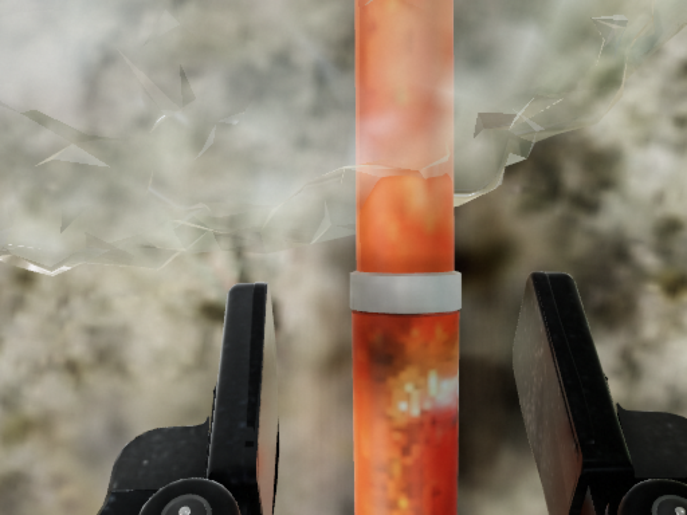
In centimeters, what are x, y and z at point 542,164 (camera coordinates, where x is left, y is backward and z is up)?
(-3.8, -14.0, 1.8)

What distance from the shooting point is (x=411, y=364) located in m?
0.121

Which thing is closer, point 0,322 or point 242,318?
point 242,318

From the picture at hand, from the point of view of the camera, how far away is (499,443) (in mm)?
141

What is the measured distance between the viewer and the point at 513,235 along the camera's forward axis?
14.0 cm

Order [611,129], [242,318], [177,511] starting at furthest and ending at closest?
[611,129] > [242,318] > [177,511]

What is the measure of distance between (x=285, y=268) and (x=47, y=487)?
61 millimetres

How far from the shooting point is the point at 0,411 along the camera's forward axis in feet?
0.461

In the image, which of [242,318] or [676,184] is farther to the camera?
[676,184]

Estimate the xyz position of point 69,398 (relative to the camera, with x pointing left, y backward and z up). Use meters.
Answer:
(0.052, -0.140, -0.027)

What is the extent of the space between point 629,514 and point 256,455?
4.5 cm

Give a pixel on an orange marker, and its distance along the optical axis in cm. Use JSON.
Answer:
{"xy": [385, 267], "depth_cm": 12.2}

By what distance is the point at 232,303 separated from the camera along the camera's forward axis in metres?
0.115

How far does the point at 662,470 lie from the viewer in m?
0.094

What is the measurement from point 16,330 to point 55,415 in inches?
0.69

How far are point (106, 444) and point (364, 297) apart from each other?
5.9 centimetres

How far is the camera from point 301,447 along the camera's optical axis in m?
0.141

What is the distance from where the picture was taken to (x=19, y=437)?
0.461 ft
